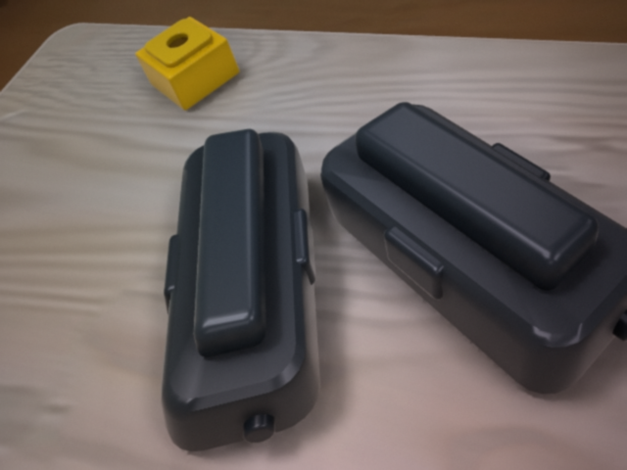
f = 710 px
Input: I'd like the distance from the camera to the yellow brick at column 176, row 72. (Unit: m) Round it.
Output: Its depth is about 0.30m.
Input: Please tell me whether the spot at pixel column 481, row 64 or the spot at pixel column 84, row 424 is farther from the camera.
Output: Probably the spot at pixel column 481, row 64.
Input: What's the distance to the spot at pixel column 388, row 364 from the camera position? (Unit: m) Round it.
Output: The camera is 0.21m from the spot at pixel column 388, row 364.
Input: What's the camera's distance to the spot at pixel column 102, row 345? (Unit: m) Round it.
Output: Looks like 0.24m.
